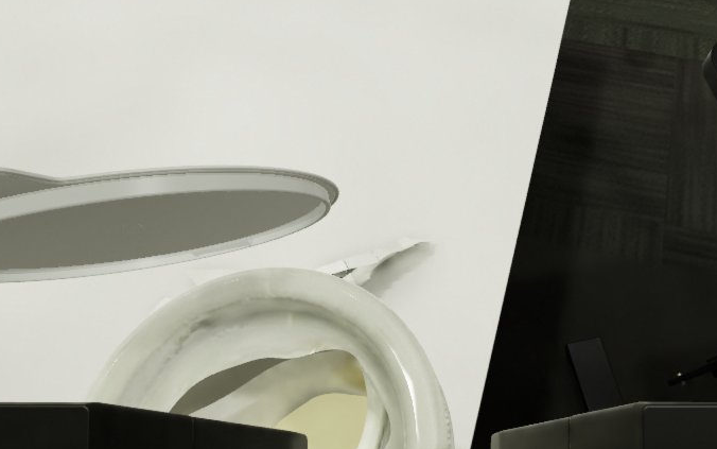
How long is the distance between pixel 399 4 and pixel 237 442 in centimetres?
50.8

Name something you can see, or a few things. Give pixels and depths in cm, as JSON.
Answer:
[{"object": "white tissue", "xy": [354, 273], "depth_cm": 36.0}]

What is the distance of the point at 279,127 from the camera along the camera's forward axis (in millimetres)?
473

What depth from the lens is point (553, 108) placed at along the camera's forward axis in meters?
1.346

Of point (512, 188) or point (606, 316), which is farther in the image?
point (606, 316)

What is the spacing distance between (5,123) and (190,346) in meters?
0.439

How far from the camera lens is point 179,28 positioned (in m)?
0.546

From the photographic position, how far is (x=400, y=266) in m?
0.396

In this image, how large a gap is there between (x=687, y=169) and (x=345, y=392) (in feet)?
4.118

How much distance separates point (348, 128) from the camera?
1.519 ft

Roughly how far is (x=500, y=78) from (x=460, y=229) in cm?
15.6

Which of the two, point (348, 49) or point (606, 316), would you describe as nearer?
point (348, 49)

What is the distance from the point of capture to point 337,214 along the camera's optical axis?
1.392 feet

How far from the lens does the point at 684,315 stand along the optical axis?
1.049 meters

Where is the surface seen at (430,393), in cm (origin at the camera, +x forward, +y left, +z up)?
(14.4, -2.0, -4.6)

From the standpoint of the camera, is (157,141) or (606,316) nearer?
(157,141)

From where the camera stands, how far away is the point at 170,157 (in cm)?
47.2

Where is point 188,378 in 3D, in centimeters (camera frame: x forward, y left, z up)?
(17.0, 5.1, -4.7)
